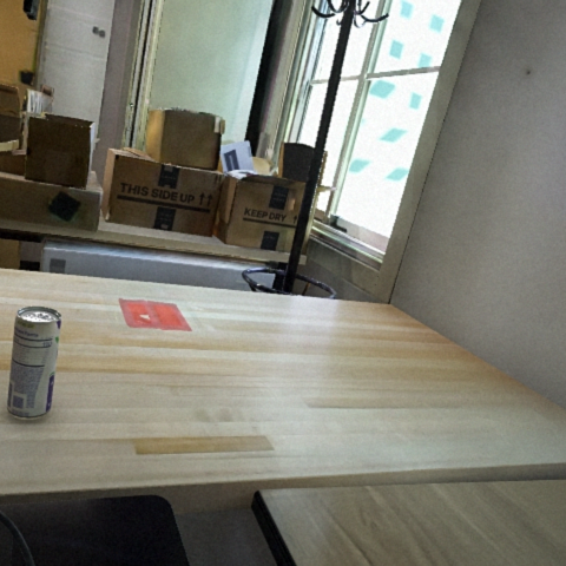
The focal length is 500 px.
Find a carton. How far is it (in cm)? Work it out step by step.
Pixel: (58, 163)
Opposite edges: (27, 148), (91, 154)
Apparent size = √((91 − 27)² + (154 − 148)²) = 64 px
Actual size ≈ 20.0 cm
Depth = focal length × actual size / apparent size = 500 × 20.0 / 64 = 156.2 cm
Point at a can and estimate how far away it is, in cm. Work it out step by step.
Pixel: (30, 355)
Opposite edges: (28, 419), (39, 306)
Apparent size = √((39 − 28)² + (419 − 306)²) = 114 px
Actual size ≈ 14.0 cm
Depth = focal length × actual size / apparent size = 500 × 14.0 / 114 = 61.4 cm
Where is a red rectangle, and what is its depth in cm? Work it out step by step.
Pixel: (183, 324)
Opposite edges: (107, 311), (198, 319)
Apparent size = √((198 − 107)² + (319 − 311)²) = 91 px
Actual size ≈ 19.1 cm
Depth = focal length × actual size / apparent size = 500 × 19.1 / 91 = 104.9 cm
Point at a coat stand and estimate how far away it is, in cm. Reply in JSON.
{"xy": [340, 51], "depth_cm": 149.3}
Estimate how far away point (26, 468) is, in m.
0.544
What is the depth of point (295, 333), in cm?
113.2
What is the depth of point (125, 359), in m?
0.840
